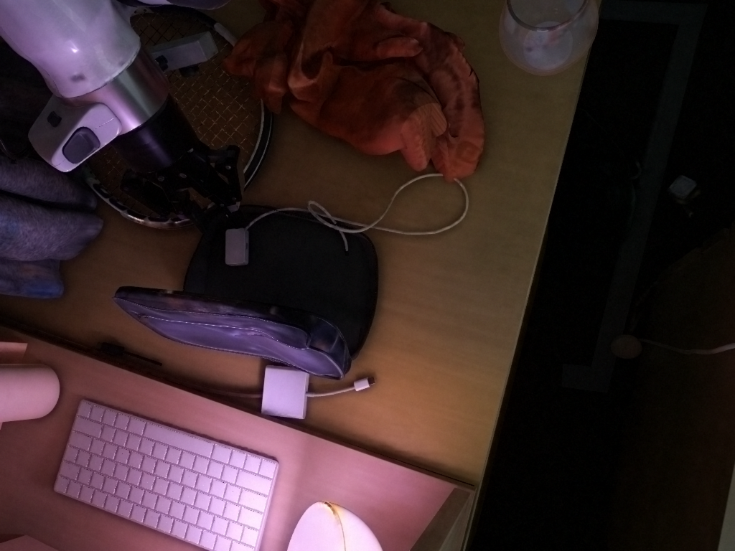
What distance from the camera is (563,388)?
132.2 cm

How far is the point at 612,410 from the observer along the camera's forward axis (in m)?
1.288

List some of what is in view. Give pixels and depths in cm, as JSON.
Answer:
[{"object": "small white charger", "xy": [232, 237], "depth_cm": 72.1}, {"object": "red orange cloth", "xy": [429, 93], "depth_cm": 59.9}, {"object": "white keyboard", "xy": [190, 482], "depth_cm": 67.7}]

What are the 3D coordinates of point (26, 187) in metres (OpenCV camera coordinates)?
(-0.389, -0.100, 0.675)

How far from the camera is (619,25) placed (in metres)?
1.407

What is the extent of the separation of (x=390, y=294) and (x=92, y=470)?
0.418 metres

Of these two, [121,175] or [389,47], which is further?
[121,175]

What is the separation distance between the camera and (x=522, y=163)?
25.70 inches

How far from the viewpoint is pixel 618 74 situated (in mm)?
1391

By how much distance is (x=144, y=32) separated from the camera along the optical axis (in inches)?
32.55

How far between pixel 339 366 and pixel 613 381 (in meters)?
0.923

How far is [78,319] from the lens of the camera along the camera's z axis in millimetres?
786

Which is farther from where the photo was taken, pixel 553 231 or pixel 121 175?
pixel 553 231

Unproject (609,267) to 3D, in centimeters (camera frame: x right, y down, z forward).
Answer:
(54.4, -1.7, 133.3)

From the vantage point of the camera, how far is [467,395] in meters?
0.632

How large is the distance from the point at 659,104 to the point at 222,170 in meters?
1.150

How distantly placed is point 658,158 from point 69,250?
3.972 feet

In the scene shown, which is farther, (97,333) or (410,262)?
(97,333)
